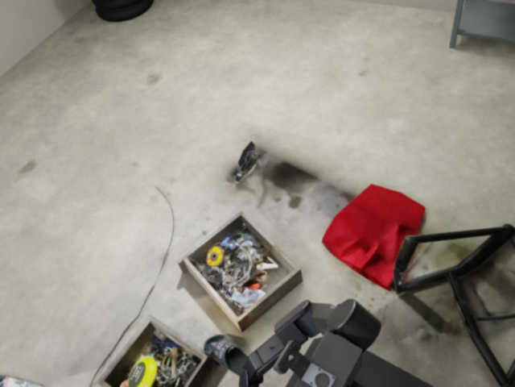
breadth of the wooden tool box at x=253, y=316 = 0.5 meters
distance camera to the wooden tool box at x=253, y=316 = 2.1 meters
